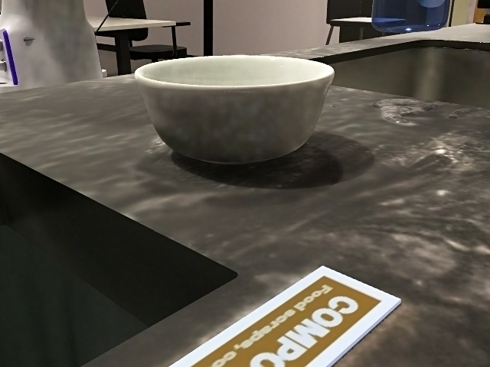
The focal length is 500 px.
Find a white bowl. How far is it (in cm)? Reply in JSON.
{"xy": [255, 120], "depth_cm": 25.7}
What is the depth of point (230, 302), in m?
0.167
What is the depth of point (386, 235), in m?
0.211
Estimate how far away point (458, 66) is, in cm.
94.6
